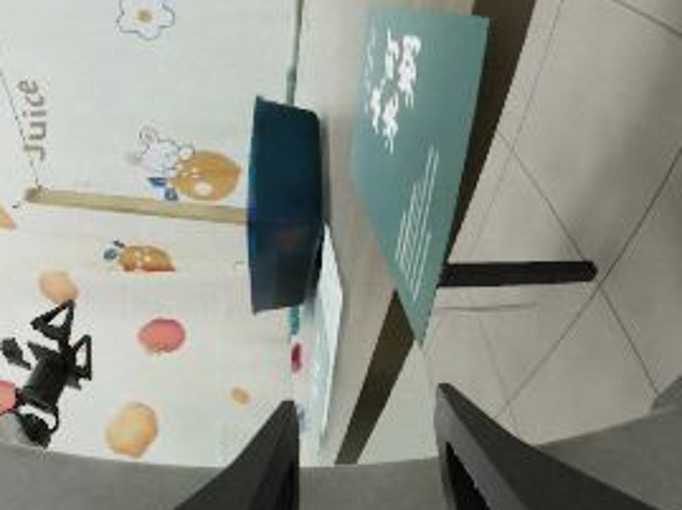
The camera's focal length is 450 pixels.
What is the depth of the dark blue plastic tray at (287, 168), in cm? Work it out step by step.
Real span ~ 6.4 cm
Edge pixels: (245, 204), (324, 204)
Span in pixels = 324 - 245 = 79 px
Depth = focal length * real span / span in pixels = 450 * 6.4 / 79 = 36.5 cm
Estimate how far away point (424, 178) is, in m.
0.13
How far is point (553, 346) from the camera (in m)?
1.14
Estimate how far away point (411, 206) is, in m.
0.14
